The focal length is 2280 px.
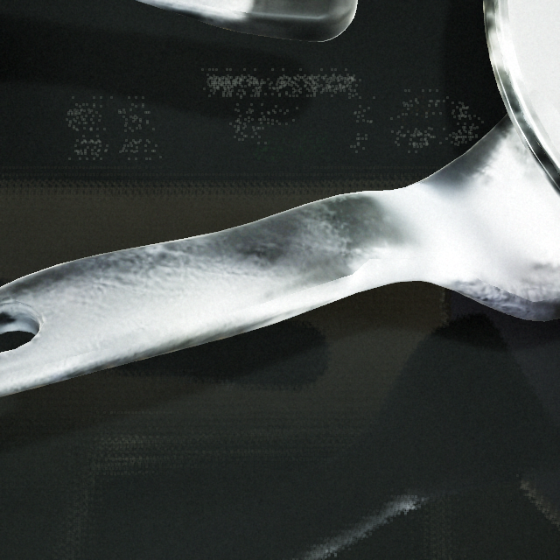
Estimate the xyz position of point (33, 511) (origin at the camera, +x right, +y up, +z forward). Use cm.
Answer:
(-7.2, -6.7, 66.3)

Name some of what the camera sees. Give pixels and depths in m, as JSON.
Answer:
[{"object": "frying pan", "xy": [136, 303], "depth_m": 0.586}]

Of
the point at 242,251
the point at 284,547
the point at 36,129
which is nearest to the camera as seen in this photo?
the point at 242,251

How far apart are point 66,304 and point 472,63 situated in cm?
23.0

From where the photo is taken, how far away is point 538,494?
67.0 centimetres

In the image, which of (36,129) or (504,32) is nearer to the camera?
(504,32)

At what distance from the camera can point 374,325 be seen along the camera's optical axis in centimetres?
70.1

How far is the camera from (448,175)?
0.663 m

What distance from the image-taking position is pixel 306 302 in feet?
1.993

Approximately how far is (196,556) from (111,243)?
113 mm

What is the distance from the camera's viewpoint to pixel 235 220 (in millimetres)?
723

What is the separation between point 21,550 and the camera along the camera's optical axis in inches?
25.82

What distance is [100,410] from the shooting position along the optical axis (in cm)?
68.2

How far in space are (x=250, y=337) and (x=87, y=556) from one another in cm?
8.9

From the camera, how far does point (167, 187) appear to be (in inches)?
28.74

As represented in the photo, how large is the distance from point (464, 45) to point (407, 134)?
0.044 metres

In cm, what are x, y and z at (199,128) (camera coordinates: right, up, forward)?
(-2.6, 5.0, 74.4)

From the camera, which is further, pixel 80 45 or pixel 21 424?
pixel 80 45
